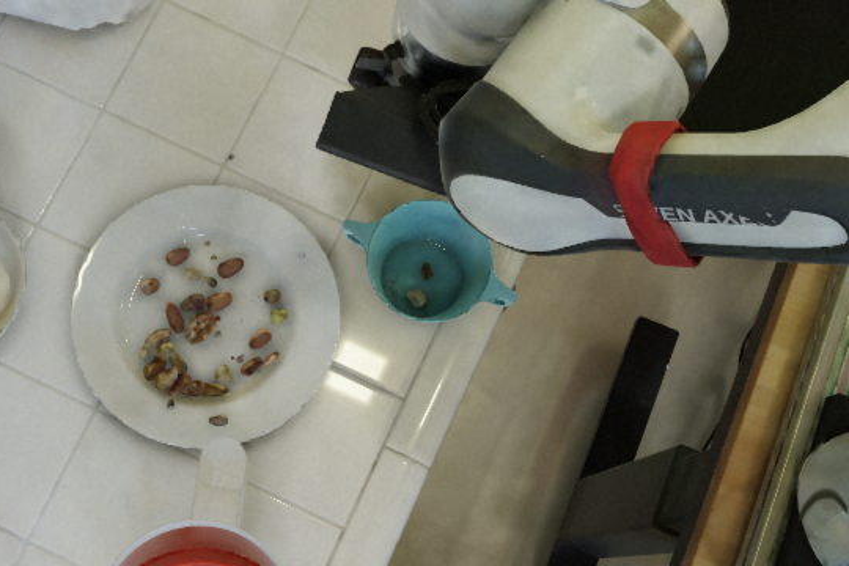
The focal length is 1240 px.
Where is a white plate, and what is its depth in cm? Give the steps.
Pixel: (258, 409)
Opposite edges: (71, 316), (341, 316)
Apparent size = 341 - 71 = 270 px
Real size ~ 21.1 cm
Depth = focal length * real size / apparent size = 1240 * 21.1 / 270 = 96.9 cm
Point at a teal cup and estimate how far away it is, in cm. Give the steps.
Pixel: (389, 260)
Opposite edges: (399, 206), (458, 317)
Apparent size = sqrt((458 - 399)**2 + (317 - 206)**2) = 126 px
Real size ~ 9.8 cm
Depth = focal length * real size / apparent size = 1240 * 9.8 / 126 = 96.4 cm
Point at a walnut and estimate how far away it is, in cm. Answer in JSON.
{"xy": [192, 332], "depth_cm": 97.4}
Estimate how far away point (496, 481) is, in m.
1.908
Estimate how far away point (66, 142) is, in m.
1.024
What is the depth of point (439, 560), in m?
1.876
